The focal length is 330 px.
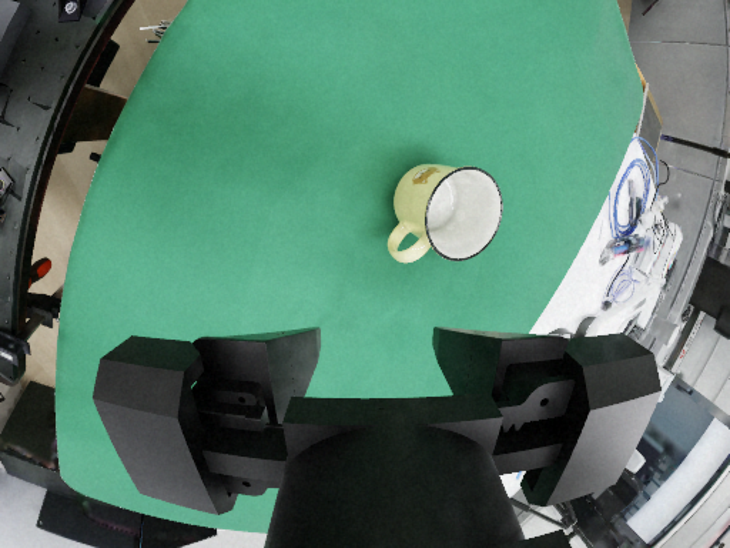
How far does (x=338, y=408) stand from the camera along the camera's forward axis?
0.226 ft

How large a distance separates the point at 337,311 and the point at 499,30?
0.42 meters

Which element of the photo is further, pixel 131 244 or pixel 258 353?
pixel 131 244

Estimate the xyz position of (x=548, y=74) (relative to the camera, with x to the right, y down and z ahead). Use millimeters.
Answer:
(263, -285, 359)

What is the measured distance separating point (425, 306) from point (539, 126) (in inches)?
12.29

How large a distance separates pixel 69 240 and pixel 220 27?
1056 millimetres

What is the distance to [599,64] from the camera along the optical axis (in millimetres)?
380

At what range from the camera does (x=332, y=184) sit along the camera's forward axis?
334mm

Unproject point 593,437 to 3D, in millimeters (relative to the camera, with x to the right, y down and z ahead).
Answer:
(67, 48, 72)

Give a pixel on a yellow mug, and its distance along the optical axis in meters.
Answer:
(422, 210), 0.302 meters

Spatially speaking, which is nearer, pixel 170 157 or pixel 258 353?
pixel 258 353

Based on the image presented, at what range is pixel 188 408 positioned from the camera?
75 mm

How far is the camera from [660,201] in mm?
626

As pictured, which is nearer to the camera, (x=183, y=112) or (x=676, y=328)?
(x=183, y=112)

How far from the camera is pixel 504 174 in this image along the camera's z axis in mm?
404

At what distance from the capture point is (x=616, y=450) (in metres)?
0.07

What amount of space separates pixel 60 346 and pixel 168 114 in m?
0.32

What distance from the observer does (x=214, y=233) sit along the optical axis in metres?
0.31
